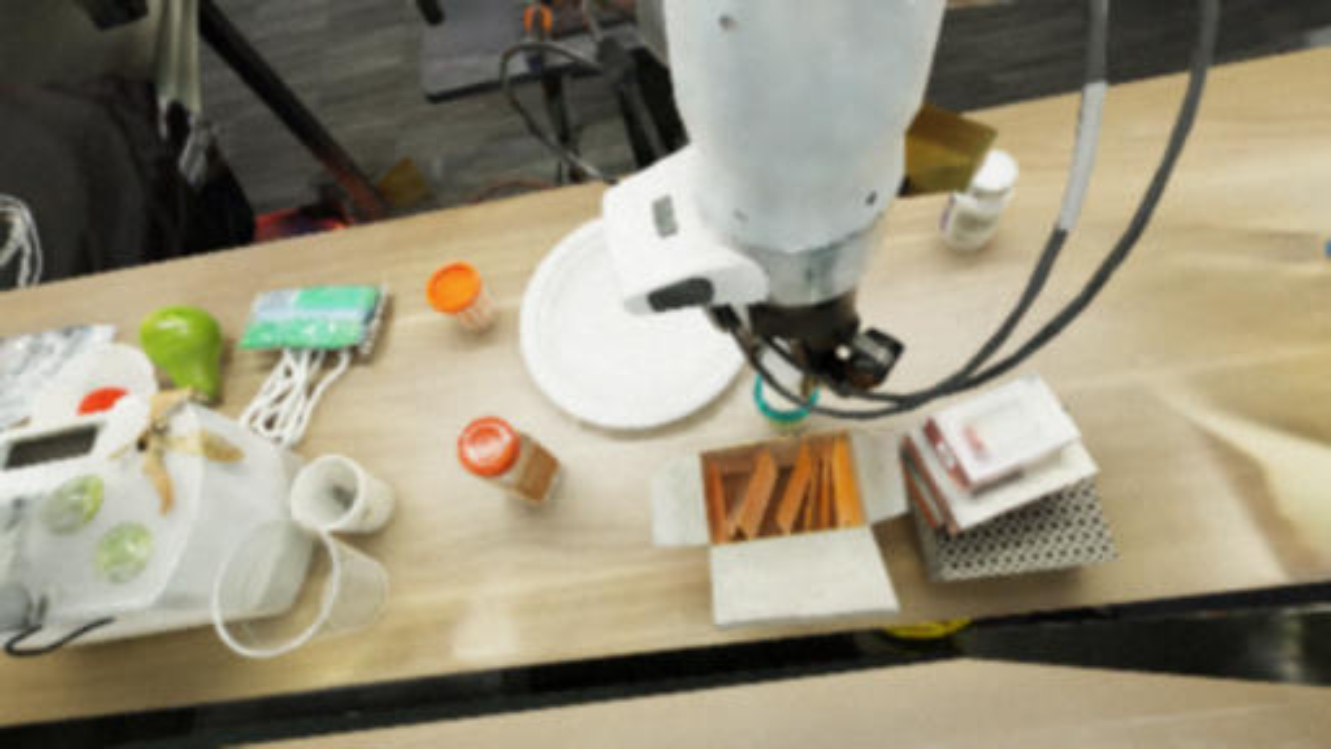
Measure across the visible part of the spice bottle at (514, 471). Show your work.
Actual size ~ 4.7 cm
Edges: (504, 492), (532, 439)
Size in pixels = sqrt((532 - 504)**2 + (492 - 439)**2) = 60 px
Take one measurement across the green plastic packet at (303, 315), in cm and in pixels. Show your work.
Actual size ~ 13.1 cm
Edges: (249, 314), (378, 317)
Size in pixels = sqrt((378 - 249)**2 + (317 - 314)**2) = 129 px
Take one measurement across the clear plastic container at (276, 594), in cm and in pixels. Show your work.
Actual size ~ 9.3 cm
Edges: (278, 520), (313, 642)
Size in pixels = sqrt((313 - 278)**2 + (642 - 520)**2) = 127 px
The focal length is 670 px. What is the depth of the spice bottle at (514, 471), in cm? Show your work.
Distance = focal length * actual size / size in pixels = 670 * 4.7 / 60 = 52.5 cm
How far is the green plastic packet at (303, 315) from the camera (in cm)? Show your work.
Distance = focal length * actual size / size in pixels = 670 * 13.1 / 129 = 68.0 cm
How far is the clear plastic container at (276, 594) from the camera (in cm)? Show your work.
Distance = focal length * actual size / size in pixels = 670 * 9.3 / 127 = 49.1 cm
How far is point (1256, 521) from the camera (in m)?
0.49
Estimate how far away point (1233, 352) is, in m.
0.54
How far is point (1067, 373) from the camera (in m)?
0.55
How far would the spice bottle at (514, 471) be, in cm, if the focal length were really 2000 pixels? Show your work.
Distance = focal length * actual size / size in pixels = 2000 * 4.7 / 60 = 156.7 cm
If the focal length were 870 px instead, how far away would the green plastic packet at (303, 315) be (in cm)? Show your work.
Distance = focal length * actual size / size in pixels = 870 * 13.1 / 129 = 88.3 cm
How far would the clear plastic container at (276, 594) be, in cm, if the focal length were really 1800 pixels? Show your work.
Distance = focal length * actual size / size in pixels = 1800 * 9.3 / 127 = 131.8 cm
